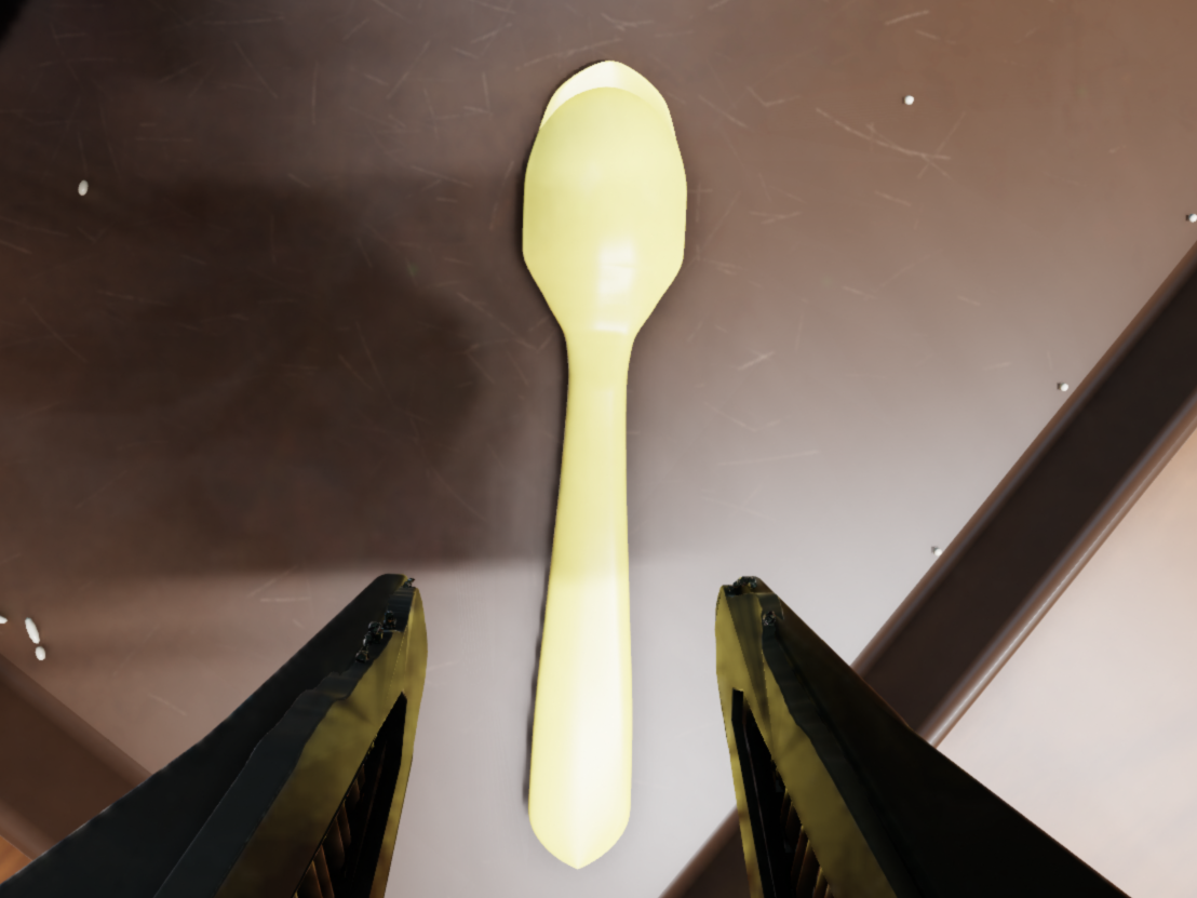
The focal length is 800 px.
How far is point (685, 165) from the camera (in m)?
0.16
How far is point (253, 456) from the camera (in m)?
0.16
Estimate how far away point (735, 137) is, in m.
0.17
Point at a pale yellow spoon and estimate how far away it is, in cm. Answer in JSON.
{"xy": [619, 269], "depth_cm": 15.5}
